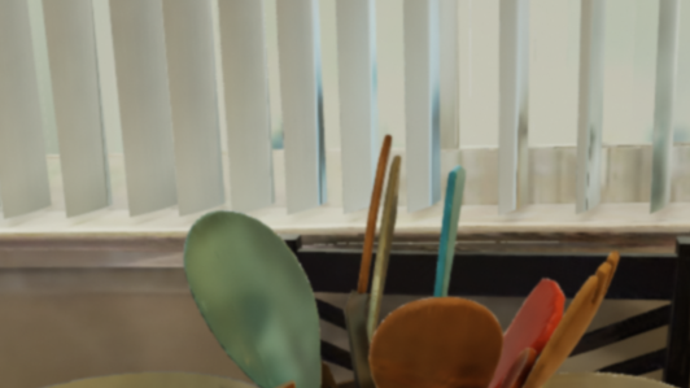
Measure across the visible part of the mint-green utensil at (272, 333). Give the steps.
Physical size ≈ 5.5 cm
Edges: (228, 356), (317, 311)
Size in pixels = √((317 − 228)² + (356 − 311)²) = 100 px
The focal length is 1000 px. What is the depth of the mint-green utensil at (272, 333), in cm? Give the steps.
Distance from the camera = focal length × physical size ÷ size in pixels = 1000 × 5.5 ÷ 100 = 55.0 cm
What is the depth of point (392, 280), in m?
1.136
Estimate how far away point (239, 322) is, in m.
0.557
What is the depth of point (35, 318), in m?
1.258
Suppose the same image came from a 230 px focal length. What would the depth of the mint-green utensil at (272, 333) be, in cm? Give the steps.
Distance from the camera = focal length × physical size ÷ size in pixels = 230 × 5.5 ÷ 100 = 12.7 cm
